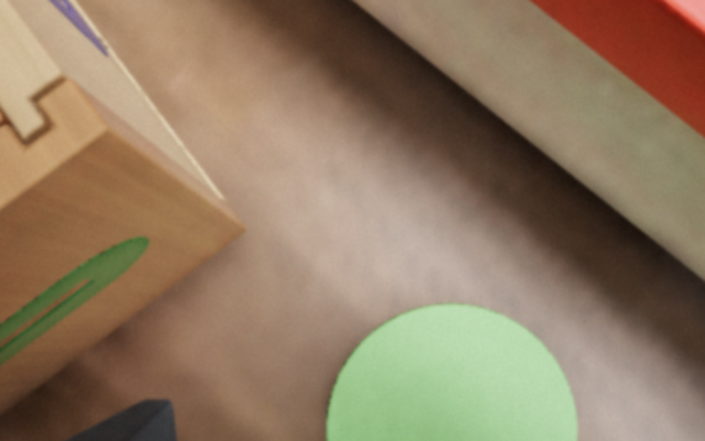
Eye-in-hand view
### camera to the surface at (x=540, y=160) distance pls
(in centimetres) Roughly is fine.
17 centimetres.

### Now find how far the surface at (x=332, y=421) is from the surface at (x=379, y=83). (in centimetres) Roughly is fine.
6 centimetres.

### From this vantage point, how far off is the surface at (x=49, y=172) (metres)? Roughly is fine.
0.08 metres.

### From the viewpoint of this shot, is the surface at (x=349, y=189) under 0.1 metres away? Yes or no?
No.

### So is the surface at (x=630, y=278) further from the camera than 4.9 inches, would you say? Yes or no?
Yes.

